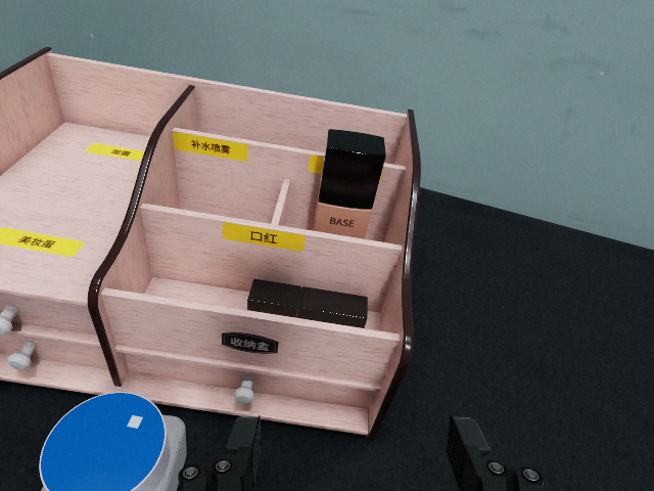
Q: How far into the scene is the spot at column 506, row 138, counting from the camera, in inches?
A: 18.8 inches
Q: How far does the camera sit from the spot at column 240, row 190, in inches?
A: 12.6 inches
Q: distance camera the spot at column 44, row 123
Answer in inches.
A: 13.1 inches
